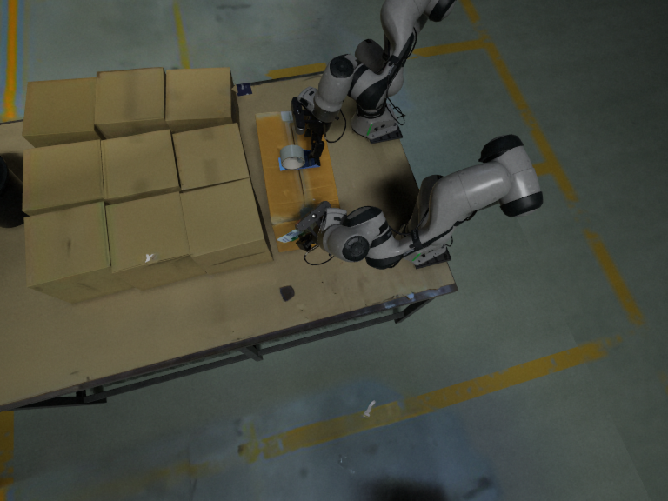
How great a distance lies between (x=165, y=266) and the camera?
1.354 metres

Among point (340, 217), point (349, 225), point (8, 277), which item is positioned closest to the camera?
point (349, 225)

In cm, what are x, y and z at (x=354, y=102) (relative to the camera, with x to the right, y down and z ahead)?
(10.2, -74.3, 190.3)

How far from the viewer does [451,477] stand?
2.167 metres

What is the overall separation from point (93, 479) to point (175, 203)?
5.580 ft

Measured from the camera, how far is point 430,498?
212.1 cm

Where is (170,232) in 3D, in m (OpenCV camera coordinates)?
(-0.576, -0.063, 1.336)

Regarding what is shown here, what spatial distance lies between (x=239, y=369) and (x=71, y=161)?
4.679ft

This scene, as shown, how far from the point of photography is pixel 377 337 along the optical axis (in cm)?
241.4

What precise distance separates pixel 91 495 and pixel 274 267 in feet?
5.447

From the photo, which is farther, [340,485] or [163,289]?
[340,485]

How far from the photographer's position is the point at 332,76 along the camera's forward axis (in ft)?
3.406

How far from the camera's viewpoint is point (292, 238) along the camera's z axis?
1494 millimetres

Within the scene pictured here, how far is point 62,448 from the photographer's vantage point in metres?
2.074

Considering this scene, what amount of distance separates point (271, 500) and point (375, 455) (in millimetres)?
614

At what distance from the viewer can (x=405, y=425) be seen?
88.32 inches

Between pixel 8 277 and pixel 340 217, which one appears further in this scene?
pixel 8 277
